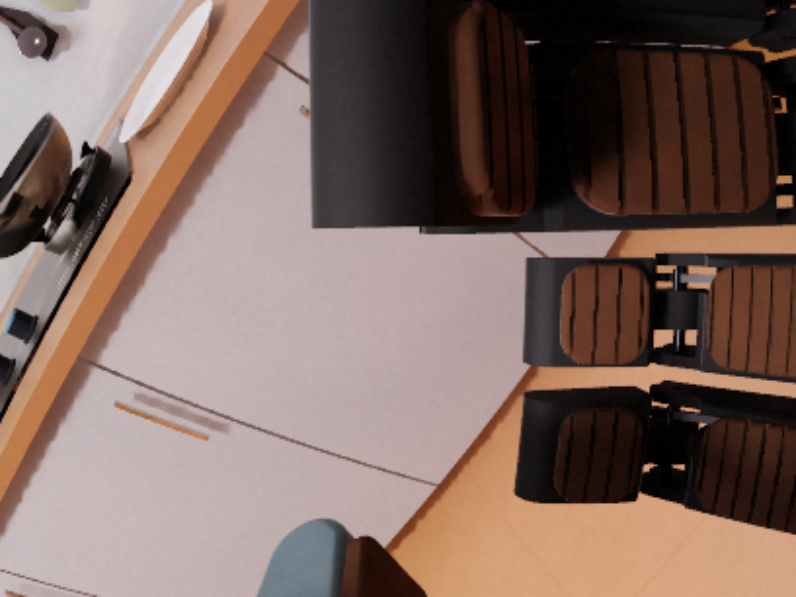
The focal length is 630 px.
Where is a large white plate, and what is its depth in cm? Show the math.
Location: (180, 47)
Opposite edges: (125, 142), (212, 3)
Size in the image = √((212 - 125)² + (142 - 3)²) = 164 px
Real size ≈ 24.0 cm
Distance = focal length × real size / size in the image = 630 × 24.0 / 164 = 92.2 cm
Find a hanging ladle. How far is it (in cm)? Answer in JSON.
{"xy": [30, 41], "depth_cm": 121.5}
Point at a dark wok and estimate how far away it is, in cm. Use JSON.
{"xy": [24, 178], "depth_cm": 85.4}
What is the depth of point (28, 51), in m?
1.213
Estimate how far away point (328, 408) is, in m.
0.944
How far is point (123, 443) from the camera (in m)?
0.841
